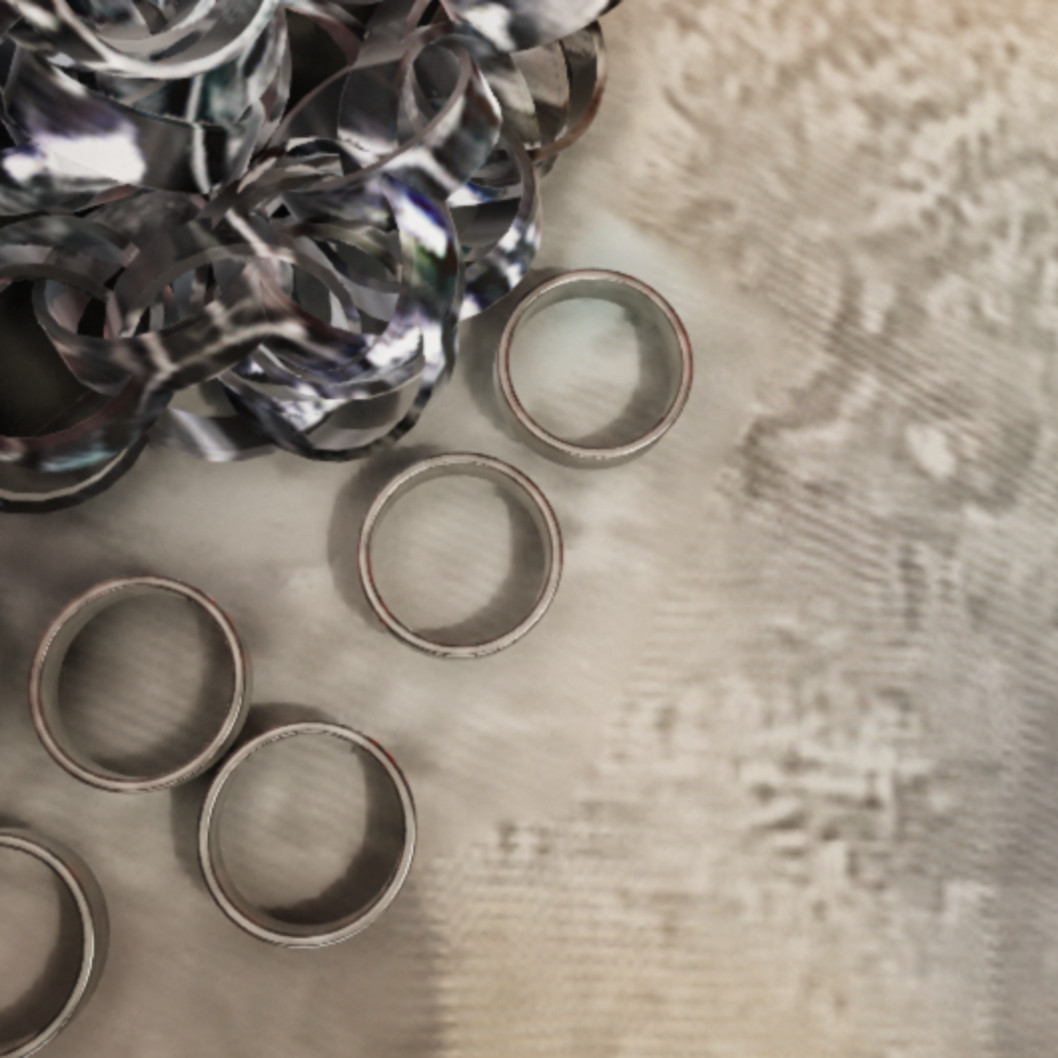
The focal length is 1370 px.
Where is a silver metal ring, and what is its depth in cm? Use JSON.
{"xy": [288, 937], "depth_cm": 23.2}
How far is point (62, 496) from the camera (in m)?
0.242
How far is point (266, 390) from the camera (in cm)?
25.4
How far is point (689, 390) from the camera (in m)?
0.261
